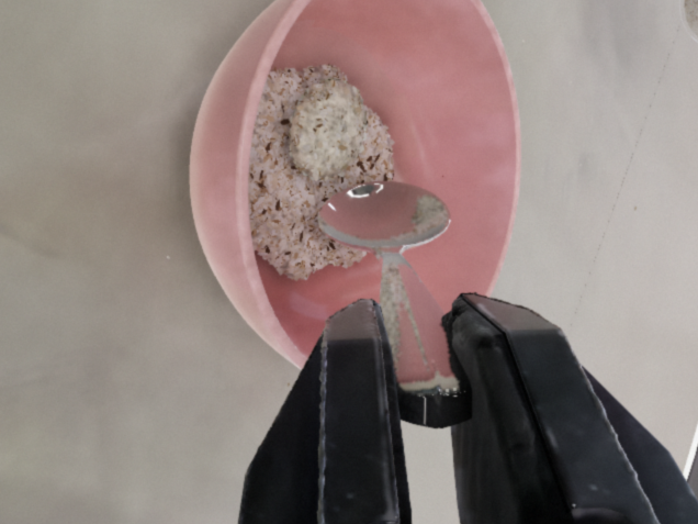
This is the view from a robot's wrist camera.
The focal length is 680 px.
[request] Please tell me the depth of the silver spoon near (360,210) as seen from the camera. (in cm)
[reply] The depth of the silver spoon near (360,210) is 23.4 cm.
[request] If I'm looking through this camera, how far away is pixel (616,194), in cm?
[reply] The range from the camera to pixel (616,194) is 47.3 cm.
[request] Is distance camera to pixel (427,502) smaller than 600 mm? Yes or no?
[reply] yes
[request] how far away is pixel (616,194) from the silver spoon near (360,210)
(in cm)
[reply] The distance from the silver spoon near (360,210) to pixel (616,194) is 30.3 cm.
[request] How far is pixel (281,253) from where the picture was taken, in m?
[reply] Pixel (281,253) is at a depth of 0.234 m.
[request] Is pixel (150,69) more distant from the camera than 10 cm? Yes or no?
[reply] yes
